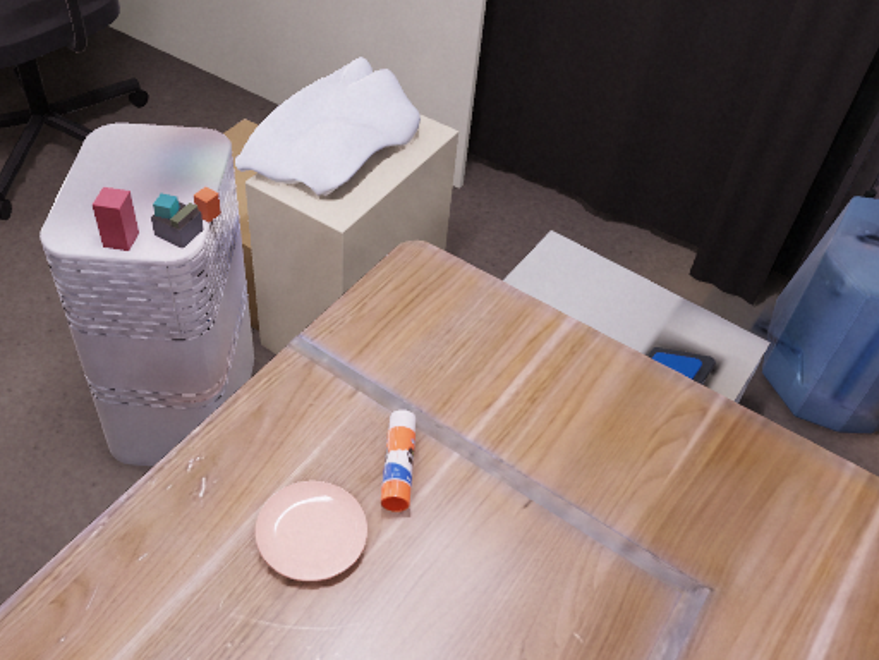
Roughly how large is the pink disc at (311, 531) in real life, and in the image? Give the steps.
Physical span ≈ 9.9 cm
Opposite edges: (255, 531), (367, 531)
Span in the image = 367 - 255 = 112 px
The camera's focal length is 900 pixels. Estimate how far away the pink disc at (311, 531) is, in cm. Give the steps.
Depth = focal length · physical span / span in the image = 900 · 9.9 / 112 = 79.6 cm
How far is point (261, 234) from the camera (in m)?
1.826
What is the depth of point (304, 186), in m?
1.747
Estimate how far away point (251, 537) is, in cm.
80.6
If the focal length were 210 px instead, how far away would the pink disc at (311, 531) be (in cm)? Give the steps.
Depth = focal length · physical span / span in the image = 210 · 9.9 / 112 = 18.6 cm
